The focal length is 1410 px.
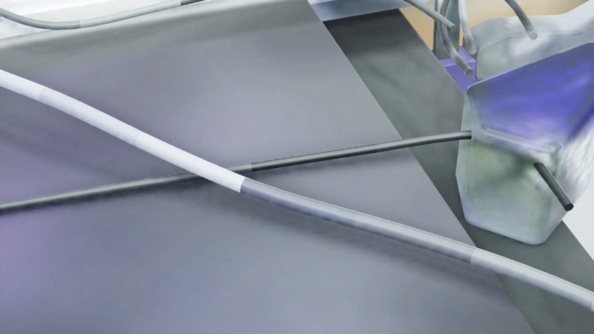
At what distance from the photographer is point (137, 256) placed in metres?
0.421

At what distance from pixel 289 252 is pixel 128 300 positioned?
5.1 cm

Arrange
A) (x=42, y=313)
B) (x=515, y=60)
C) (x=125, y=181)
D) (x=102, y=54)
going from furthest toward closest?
(x=515, y=60) > (x=102, y=54) > (x=125, y=181) > (x=42, y=313)

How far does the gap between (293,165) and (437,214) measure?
0.050 meters

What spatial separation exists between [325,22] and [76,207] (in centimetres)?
16.8

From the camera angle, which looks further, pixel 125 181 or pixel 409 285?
pixel 125 181

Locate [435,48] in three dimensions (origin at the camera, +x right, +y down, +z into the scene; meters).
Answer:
(0.060, -0.051, 0.607)

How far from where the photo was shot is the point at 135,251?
1.387ft

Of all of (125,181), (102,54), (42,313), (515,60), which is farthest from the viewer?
(515,60)

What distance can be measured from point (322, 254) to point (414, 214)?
0.035 m

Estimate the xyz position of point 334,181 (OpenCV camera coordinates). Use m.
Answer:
(0.012, 0.005, 0.450)

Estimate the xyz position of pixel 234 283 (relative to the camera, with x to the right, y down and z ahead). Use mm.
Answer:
(-18, 34, 412)

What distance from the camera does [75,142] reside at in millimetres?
465

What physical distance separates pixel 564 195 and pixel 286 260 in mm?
87

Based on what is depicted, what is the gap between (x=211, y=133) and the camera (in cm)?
47.0

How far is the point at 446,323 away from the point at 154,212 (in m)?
0.099

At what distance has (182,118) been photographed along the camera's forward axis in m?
0.476

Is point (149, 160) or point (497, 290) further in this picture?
point (149, 160)

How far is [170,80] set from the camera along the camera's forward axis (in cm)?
49.3

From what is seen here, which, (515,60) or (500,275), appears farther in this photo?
(515,60)

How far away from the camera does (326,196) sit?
0.445 m

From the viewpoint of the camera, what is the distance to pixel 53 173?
45.2cm

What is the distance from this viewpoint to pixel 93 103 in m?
0.482
